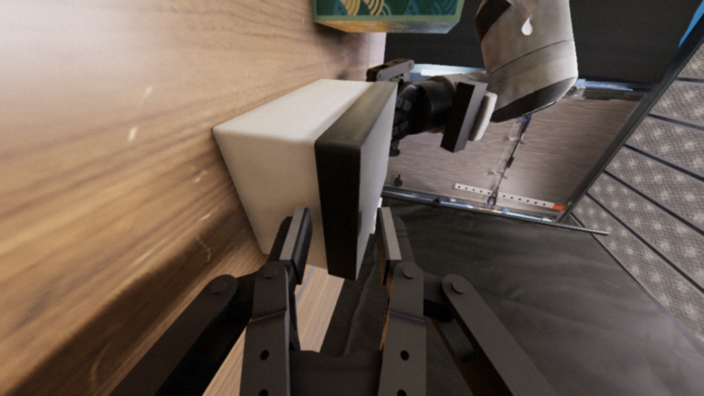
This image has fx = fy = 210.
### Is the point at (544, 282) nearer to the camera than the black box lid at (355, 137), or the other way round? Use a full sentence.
Of the black box lid at (355, 137) and the point at (544, 282), the one in front from the camera's view is the black box lid at (355, 137).

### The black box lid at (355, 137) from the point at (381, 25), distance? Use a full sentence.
The 3D distance between the black box lid at (355, 137) and the point at (381, 25) comes to 18.1 centimetres.

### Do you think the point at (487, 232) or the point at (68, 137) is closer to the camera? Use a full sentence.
Comparing the point at (487, 232) with the point at (68, 137), the nearer to the camera is the point at (68, 137).

